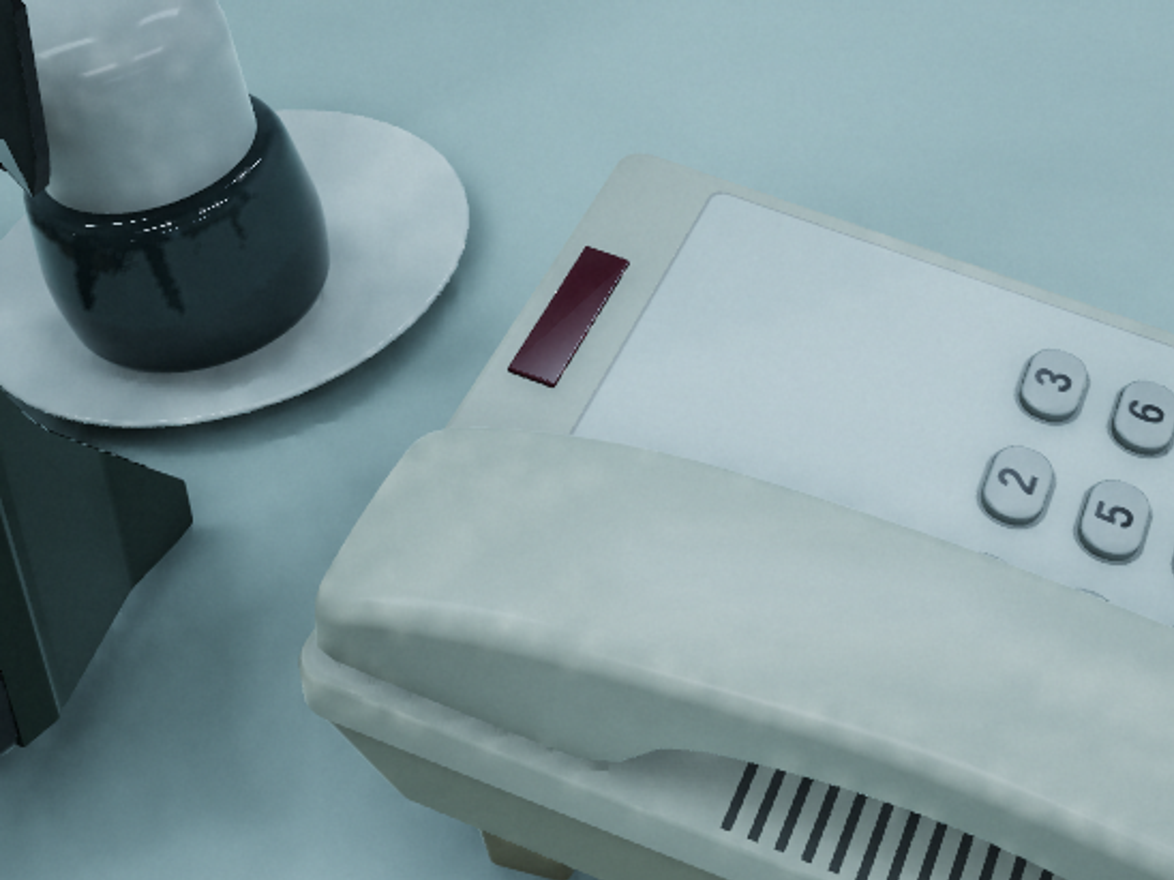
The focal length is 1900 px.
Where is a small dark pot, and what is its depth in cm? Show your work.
Pixel: (247, 270)
Endpoints: (56, 307), (318, 195)
Span in pixels = √((318 - 56)² + (307 - 195)²) = 285 px
Actual span ≈ 7.1 cm
Depth = focal length × actual span / span in pixels = 1900 × 7.1 / 285 = 47.3 cm
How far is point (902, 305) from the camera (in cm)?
38.8
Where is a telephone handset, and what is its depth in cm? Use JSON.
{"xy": [746, 628], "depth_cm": 29.0}
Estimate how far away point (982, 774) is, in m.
0.279
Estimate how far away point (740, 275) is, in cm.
38.8
